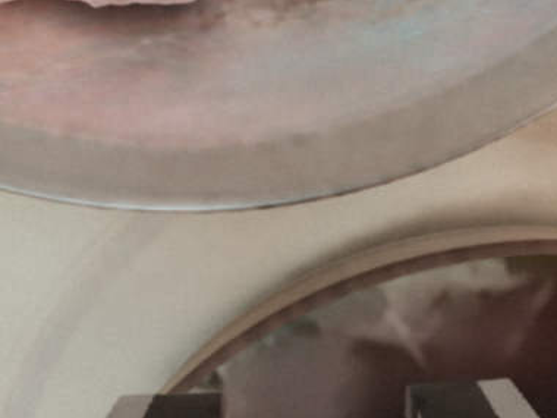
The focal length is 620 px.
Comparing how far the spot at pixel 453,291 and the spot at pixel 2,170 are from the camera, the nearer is the spot at pixel 2,170.
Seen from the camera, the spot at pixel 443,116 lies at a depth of 0.124 m.
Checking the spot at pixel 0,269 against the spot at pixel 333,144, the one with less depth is the spot at pixel 333,144.
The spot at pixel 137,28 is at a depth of 0.189 m.
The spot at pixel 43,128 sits 0.132 m from the camera.
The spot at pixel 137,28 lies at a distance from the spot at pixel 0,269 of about 0.092 m.
